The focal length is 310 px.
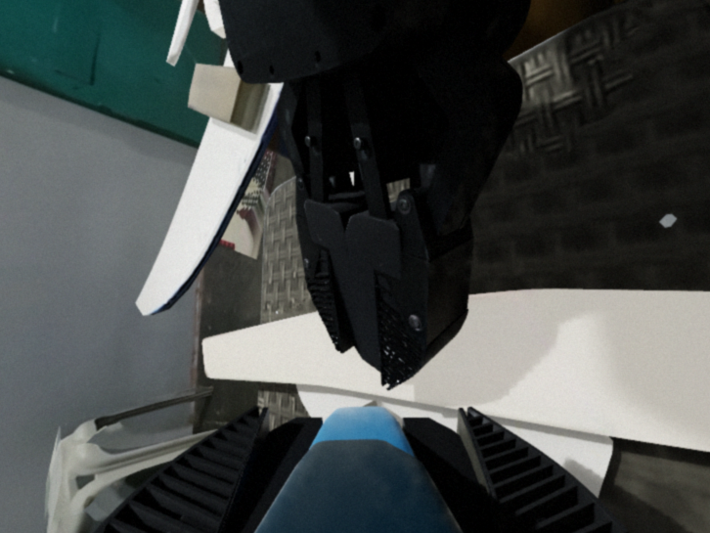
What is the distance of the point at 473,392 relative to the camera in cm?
12.9

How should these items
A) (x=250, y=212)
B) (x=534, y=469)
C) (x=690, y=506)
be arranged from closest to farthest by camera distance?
(x=534, y=469)
(x=690, y=506)
(x=250, y=212)

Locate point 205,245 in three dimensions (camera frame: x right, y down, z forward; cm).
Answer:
(-19.6, -2.7, 40.8)

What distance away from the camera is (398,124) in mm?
96

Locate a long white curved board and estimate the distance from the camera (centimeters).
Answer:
(223, 144), 39.9 centimeters

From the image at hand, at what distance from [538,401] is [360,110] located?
0.12 meters

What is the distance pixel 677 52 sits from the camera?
0.11 metres

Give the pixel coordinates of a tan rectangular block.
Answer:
[247,108]

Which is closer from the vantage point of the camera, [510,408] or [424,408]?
[510,408]

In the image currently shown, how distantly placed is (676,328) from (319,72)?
12.7cm

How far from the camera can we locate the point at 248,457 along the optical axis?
78mm

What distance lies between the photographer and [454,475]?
77 millimetres

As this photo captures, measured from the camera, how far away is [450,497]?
0.231ft

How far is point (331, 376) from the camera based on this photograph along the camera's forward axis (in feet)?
0.61

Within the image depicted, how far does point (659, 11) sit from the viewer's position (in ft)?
0.39

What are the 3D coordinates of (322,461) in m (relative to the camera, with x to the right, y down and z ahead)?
(-0.006, 0.038, 0.061)

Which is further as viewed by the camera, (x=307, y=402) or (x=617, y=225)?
(x=307, y=402)

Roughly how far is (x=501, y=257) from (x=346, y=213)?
0.267 feet

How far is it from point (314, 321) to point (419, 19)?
0.562 feet
